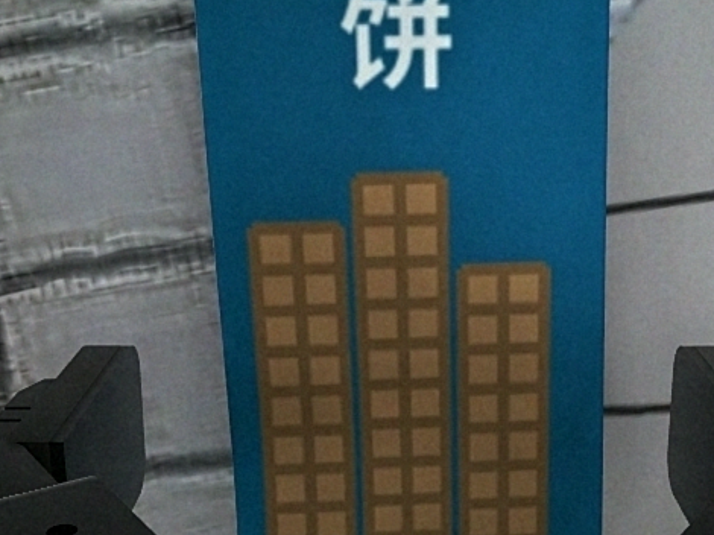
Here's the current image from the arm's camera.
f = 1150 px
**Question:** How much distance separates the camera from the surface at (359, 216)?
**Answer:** roughly 0.145 m

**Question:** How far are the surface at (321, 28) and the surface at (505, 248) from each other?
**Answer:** roughly 0.036 m

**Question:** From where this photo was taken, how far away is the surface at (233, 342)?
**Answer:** roughly 0.148 m

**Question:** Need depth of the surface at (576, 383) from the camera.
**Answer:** roughly 0.152 m

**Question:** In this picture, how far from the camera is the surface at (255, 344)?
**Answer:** roughly 0.149 m

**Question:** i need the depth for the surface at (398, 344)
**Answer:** roughly 0.149 m

